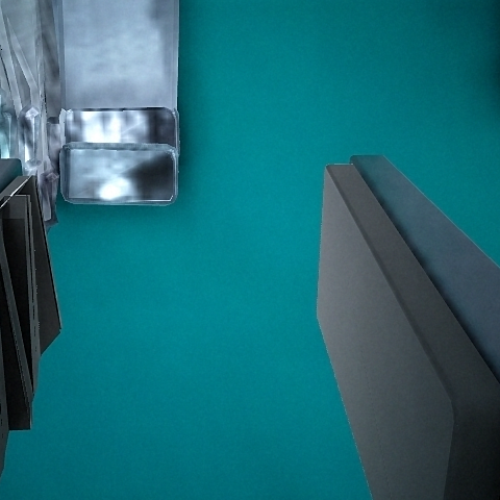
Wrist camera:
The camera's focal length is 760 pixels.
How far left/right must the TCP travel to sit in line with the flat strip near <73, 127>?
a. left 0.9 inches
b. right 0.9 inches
a. left 0.9 inches
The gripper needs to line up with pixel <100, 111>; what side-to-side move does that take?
Left 0.7 inches
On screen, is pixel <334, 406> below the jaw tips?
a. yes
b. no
a. yes
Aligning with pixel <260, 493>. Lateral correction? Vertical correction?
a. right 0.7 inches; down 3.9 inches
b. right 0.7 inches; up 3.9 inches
a. right 0.7 inches; down 3.9 inches
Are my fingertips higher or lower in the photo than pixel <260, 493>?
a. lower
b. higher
b. higher
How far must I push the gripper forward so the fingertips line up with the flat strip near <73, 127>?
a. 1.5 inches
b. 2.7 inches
b. 2.7 inches
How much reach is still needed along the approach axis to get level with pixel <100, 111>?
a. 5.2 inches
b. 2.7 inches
b. 2.7 inches
